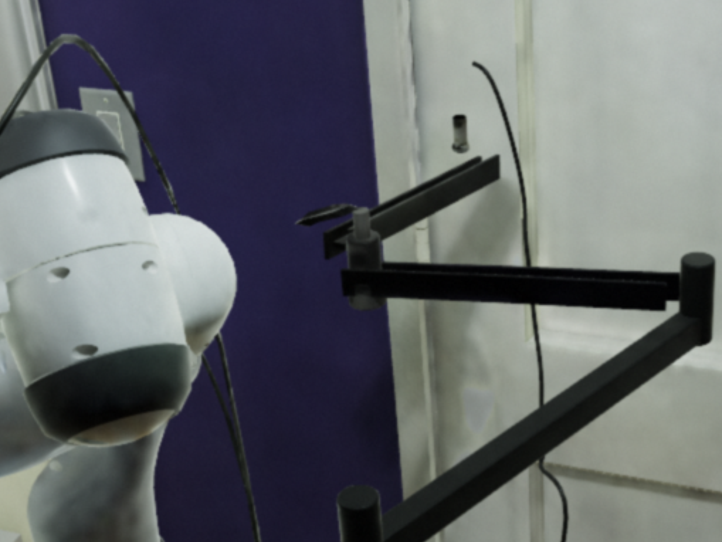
How far back from the lens is the point at (107,3)?
=> 183 centimeters
How far back from the lens is the point at (151,521)?
=> 130 centimeters
How far back from the lens is the point at (559,240)?
=> 175 centimeters
